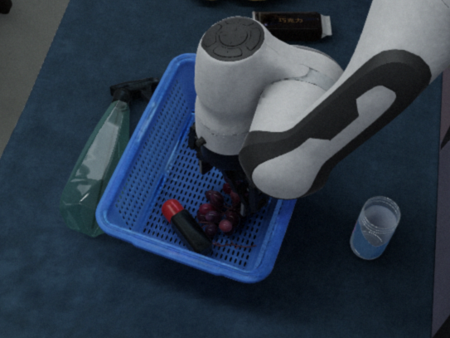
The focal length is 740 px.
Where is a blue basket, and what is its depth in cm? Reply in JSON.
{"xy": [106, 207], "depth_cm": 104.7}
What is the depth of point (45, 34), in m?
2.36
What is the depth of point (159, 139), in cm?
116.7
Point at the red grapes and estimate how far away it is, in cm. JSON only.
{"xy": [216, 203], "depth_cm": 113.3}
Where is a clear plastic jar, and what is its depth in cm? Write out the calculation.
Location: (379, 218)
Endpoints: (357, 219), (391, 236)
Span in pixels = √((391 − 357)² + (236 − 219)²) = 38 px
True span ≈ 5.4 cm
Depth = focal length × true span / span in pixels = 740 × 5.4 / 38 = 105.2 cm
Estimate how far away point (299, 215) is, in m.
1.16
